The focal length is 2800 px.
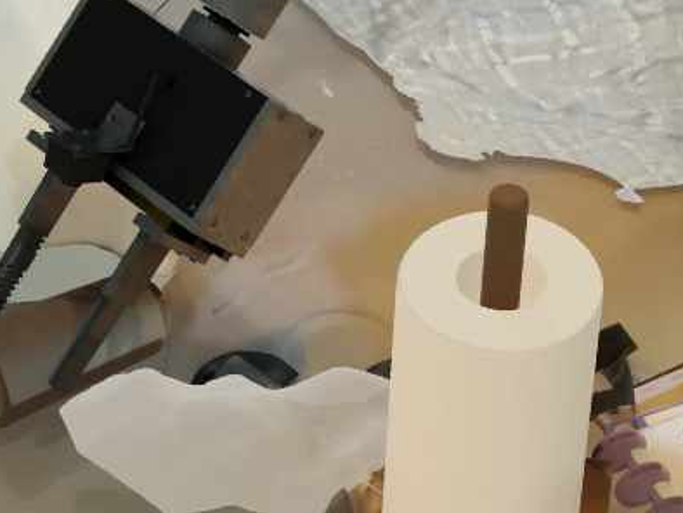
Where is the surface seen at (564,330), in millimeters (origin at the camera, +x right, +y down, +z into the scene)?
(98, 32, 1235)

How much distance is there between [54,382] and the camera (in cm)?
142.9

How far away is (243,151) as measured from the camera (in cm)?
138.1

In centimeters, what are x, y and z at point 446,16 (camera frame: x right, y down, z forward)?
(6.4, -14.7, 172.6)

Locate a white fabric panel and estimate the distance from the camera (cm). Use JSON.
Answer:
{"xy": [583, 19], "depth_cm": 173.1}

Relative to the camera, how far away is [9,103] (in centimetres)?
153.5

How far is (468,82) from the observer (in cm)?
167.9

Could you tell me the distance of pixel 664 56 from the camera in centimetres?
170.9

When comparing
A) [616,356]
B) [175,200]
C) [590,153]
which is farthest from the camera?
[590,153]

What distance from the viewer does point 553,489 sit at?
1.30m

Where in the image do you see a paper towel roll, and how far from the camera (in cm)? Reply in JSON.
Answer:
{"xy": [463, 416], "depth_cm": 125.5}

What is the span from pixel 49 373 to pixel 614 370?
11.85 inches

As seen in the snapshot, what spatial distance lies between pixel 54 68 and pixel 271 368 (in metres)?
0.20

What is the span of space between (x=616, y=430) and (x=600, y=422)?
21 millimetres

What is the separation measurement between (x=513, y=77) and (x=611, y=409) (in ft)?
0.90

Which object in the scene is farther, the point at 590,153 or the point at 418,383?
the point at 590,153

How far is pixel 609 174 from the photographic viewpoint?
1.63 m

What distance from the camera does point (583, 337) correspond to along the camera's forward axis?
4.072 feet

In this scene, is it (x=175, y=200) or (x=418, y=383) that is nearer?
(x=418, y=383)
